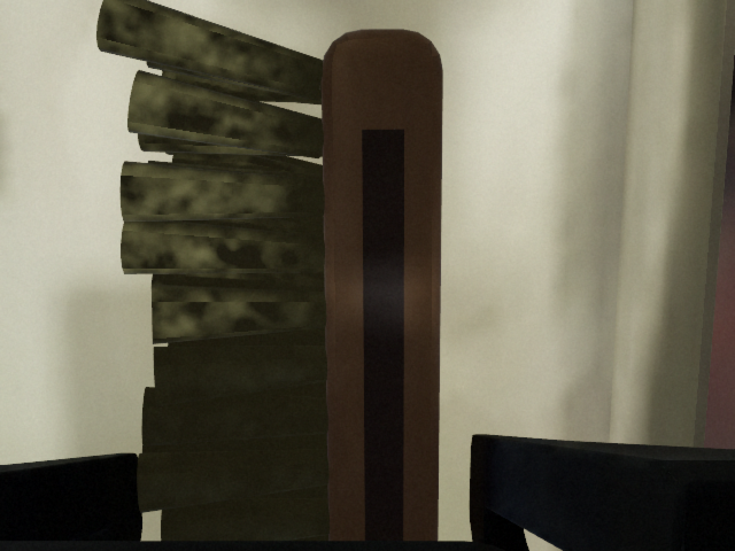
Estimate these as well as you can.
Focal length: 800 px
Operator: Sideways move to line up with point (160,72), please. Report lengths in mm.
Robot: Left by 24 mm
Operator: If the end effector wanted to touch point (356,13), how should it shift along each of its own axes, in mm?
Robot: Right by 8 mm, then up by 75 mm, then forward by 17 mm
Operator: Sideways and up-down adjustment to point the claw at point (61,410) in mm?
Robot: Left by 45 mm, then up by 7 mm
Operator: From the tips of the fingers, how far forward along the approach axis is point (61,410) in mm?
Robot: 15 mm
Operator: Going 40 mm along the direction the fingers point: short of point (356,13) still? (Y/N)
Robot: N
